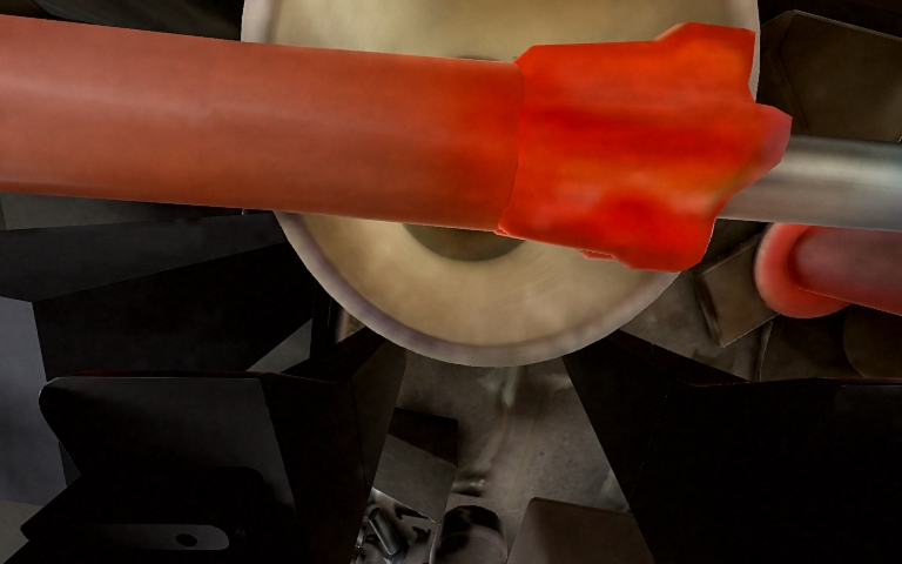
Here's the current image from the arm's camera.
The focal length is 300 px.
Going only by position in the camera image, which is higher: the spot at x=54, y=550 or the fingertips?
The fingertips
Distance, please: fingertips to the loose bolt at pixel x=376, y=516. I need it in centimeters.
Around 14.2 cm
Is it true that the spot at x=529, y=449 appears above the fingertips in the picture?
No
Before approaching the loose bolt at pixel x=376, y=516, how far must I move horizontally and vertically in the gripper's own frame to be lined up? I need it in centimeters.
Left by 5.4 cm and down by 13.1 cm
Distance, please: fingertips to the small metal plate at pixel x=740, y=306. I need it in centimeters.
Around 11.9 cm
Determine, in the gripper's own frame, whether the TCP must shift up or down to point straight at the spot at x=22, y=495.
Down
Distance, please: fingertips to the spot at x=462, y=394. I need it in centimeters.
Around 6.2 cm
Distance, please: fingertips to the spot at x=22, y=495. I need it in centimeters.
Around 30.7 cm
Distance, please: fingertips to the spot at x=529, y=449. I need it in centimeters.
Around 9.7 cm
